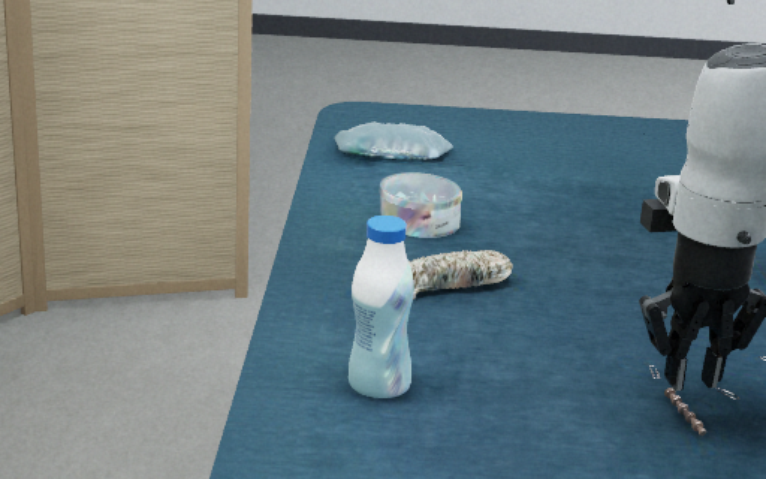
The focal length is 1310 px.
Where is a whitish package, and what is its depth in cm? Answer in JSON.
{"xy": [421, 136], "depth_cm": 197.0}
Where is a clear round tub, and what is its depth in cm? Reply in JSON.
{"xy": [446, 222], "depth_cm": 171.0}
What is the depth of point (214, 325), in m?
3.000
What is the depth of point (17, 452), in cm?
249.9
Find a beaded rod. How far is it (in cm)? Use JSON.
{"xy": [673, 398], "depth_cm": 135.6}
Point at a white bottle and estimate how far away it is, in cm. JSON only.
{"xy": [370, 295], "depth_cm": 129.0}
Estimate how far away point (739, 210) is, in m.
1.201
